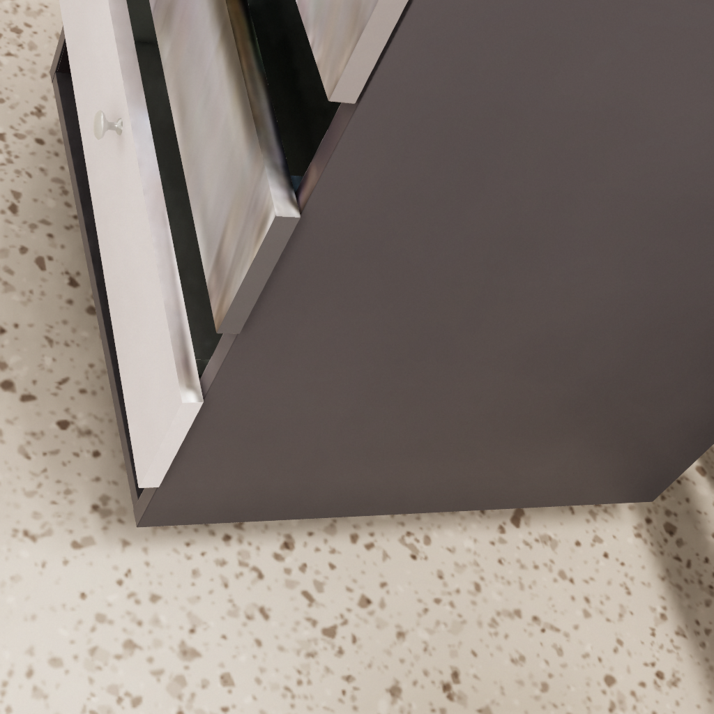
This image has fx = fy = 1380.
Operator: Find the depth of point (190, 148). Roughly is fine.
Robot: About 109 cm
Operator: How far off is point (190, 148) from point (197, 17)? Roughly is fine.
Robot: About 10 cm
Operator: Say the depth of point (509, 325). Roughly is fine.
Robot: About 114 cm
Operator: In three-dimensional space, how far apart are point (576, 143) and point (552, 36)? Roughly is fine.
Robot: About 11 cm
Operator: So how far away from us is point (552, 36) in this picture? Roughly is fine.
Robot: About 86 cm
